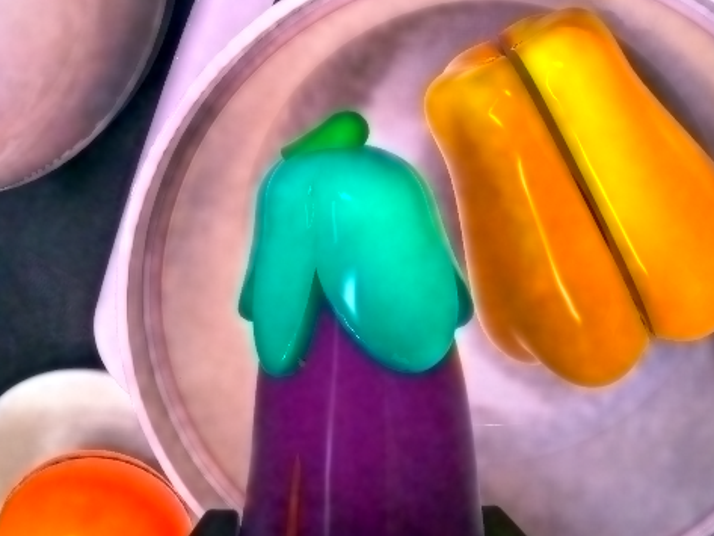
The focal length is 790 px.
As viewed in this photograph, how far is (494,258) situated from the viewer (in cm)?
12.9

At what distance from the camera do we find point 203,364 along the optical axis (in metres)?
0.139

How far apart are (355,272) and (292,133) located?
90 millimetres

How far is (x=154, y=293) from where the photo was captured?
12.2cm

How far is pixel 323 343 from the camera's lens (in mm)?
76

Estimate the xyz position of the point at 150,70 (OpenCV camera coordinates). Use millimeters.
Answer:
(-52, -51, 194)

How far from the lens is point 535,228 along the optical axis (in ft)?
0.388

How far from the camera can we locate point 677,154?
0.119 meters

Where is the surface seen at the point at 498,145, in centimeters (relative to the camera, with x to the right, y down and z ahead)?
(2.1, -1.8, 11.6)

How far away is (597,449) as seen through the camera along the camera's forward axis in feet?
0.540

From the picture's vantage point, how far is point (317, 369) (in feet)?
0.251
